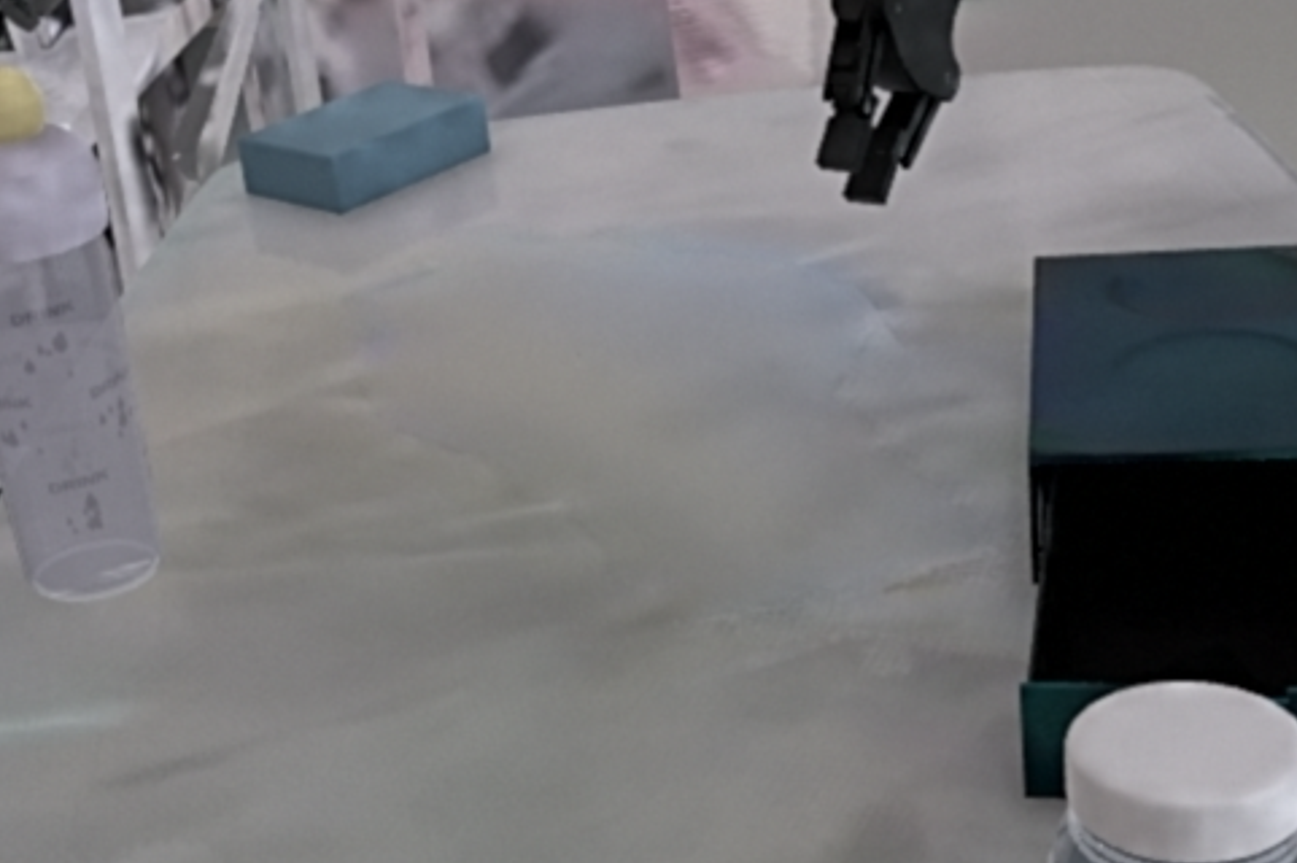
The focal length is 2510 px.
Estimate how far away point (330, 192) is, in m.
1.577
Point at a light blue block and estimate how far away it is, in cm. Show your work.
Pixel: (397, 117)
Edge pixels: (245, 193), (485, 100)
Size in pixels = sqrt((485 - 245)^2 + (193 - 100)^2) = 257 px
Real size ≈ 16.7 cm
Depth = focal length * real size / size in pixels = 2510 * 16.7 / 257 = 163.1 cm
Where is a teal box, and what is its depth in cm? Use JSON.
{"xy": [1255, 556], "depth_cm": 99.7}
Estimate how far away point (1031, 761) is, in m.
0.888
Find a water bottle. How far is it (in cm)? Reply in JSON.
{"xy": [33, 343], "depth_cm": 107.1}
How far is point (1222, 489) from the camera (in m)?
1.075
